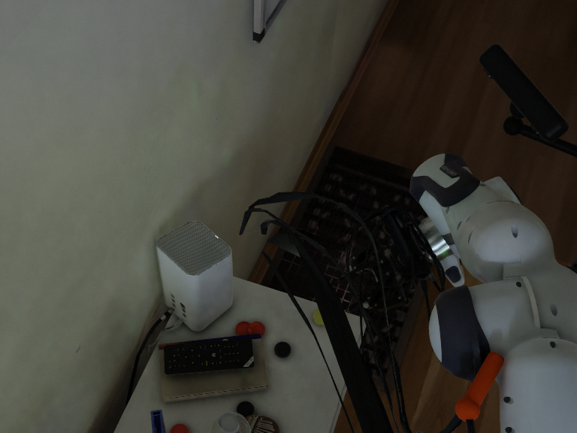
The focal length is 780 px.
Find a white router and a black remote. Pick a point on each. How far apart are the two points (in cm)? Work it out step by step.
White router: pixel (185, 278), depth ≈ 132.4 cm
Black remote: pixel (191, 360), depth ≈ 139.2 cm
Difference across the image ≈ 15.1 cm
Depth difference = 139.2 − 132.4 = 6.8 cm
Straight-line distance = √(difference across the image² + depth difference²) = √(15.1² + 6.8²) = 16.6 cm
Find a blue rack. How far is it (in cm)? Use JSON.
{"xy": [158, 414], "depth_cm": 113.0}
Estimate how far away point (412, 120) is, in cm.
270.2
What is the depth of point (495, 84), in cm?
283.0
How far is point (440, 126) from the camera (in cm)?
269.2
